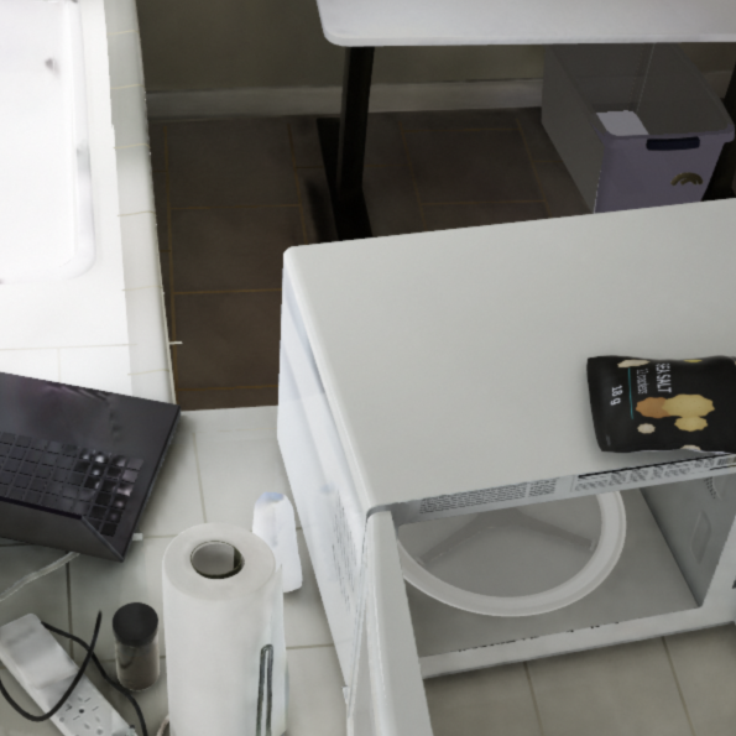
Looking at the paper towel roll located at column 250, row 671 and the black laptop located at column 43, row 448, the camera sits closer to the paper towel roll.
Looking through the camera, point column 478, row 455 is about 1.33 m away.
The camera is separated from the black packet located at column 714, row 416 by 1.34 m.
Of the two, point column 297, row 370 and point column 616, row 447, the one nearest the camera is point column 616, row 447.
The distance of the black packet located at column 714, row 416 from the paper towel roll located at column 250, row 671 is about 0.48 m.
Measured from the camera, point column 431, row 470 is 1.31 m away.
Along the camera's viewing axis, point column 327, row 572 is 1.51 m out.
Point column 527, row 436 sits 1.35 m from the camera.
